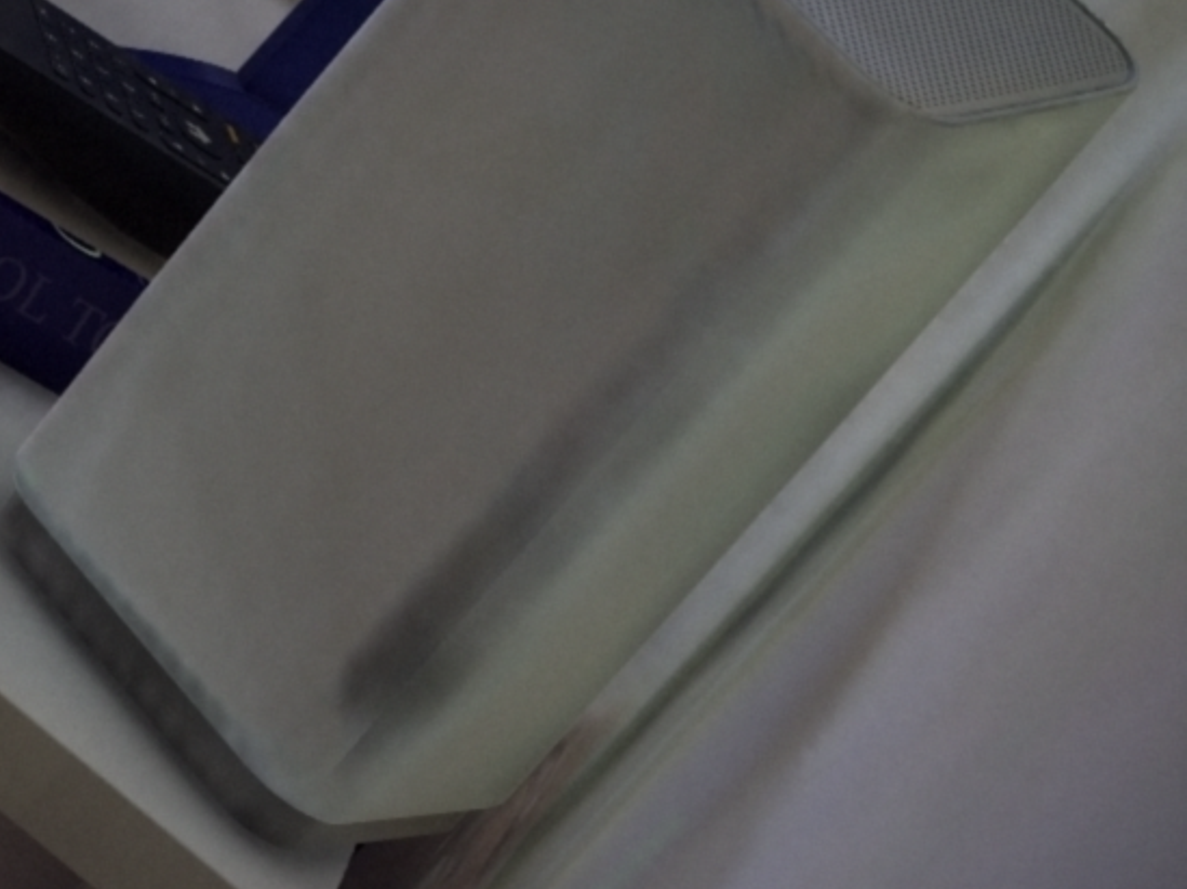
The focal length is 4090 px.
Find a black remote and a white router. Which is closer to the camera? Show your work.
Black remote: at (91, 89), depth ≈ 91.6 cm
White router: at (424, 362), depth ≈ 78.0 cm
Comparison: 78.0 < 91.6
Closer: white router
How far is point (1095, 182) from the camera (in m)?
0.861
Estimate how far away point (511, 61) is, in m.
0.776
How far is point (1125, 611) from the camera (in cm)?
50.1
